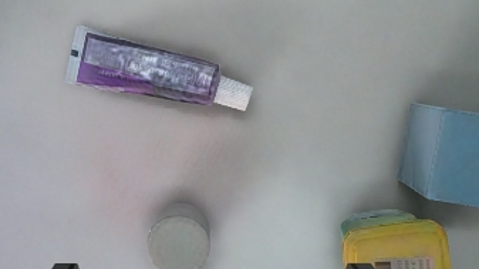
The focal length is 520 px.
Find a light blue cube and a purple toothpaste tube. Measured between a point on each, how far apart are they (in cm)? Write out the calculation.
Light blue cube: pixel (461, 158), depth ≈ 39.5 cm
Purple toothpaste tube: pixel (94, 50), depth ≈ 46.0 cm
Gap across the image ≈ 30.5 cm
Depth gap = 46.0 - 39.5 = 6.5 cm
Straight-line distance = √(gap across the image² + depth gap²) = √(30.5² + 6.5²) = 31.2 cm
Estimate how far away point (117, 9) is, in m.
0.46
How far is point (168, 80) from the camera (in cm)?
43.5
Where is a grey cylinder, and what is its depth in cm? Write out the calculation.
Location: (186, 248)
Opposite edges: (148, 239), (210, 239)
Span in the image = 210 - 148 = 62 px
Physical span ≈ 5.3 cm
Depth = focal length × physical span / span in the image = 520 × 5.3 / 62 = 44.5 cm
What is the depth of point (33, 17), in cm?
46.2
